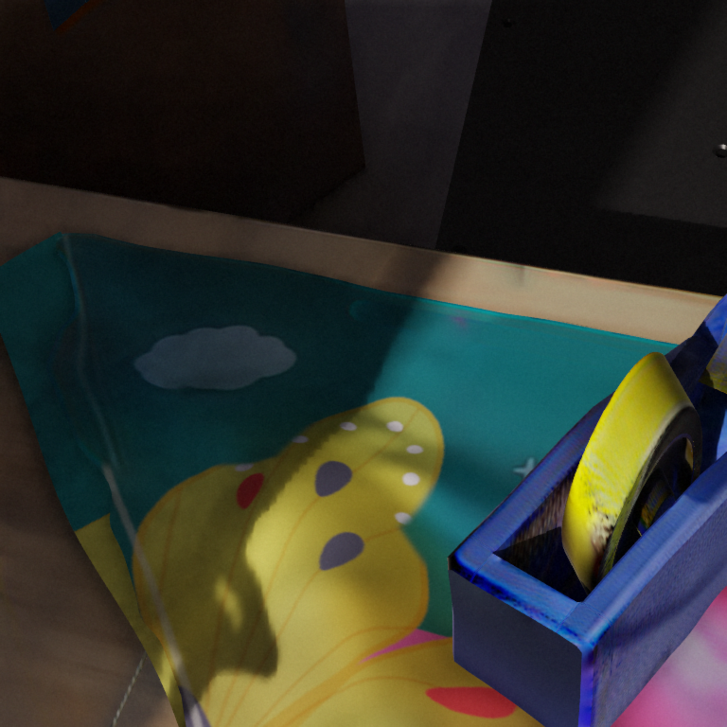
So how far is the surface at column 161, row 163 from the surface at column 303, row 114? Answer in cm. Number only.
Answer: 16.8
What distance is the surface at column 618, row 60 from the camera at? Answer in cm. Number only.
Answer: 113.5
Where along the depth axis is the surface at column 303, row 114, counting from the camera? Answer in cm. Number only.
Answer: 151.3
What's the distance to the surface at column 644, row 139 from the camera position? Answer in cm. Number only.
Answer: 108.1
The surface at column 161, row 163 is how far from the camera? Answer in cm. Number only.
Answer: 140.7
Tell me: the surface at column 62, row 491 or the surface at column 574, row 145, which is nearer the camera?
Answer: surface at column 62, row 491
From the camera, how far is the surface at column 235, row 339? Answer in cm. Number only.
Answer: 79.4
